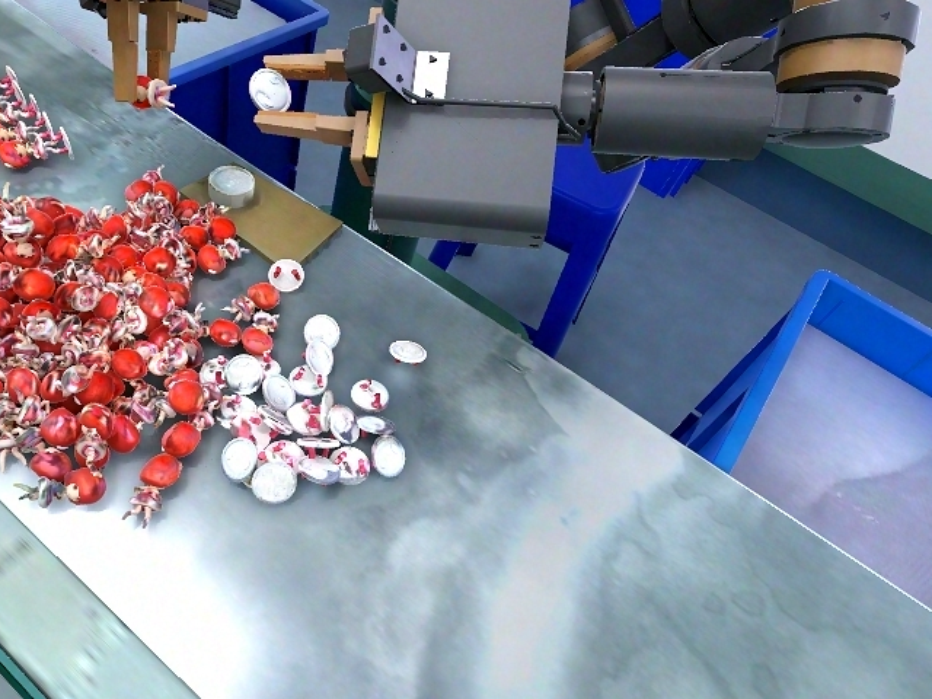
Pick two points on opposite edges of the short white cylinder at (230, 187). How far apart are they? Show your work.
Real size ≈ 3.5 cm
Edge pixels: (208, 187), (254, 187)
Size in the image = 254 − 208 = 46 px
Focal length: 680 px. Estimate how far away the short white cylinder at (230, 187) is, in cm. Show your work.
Depth = focal length × real size / size in the image = 680 × 3.5 / 46 = 51.7 cm
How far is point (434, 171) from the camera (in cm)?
33.8
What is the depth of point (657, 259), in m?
1.84
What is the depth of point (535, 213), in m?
0.33
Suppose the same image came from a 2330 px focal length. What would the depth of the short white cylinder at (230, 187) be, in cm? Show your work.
Depth = focal length × real size / size in the image = 2330 × 3.5 / 46 = 177.3 cm
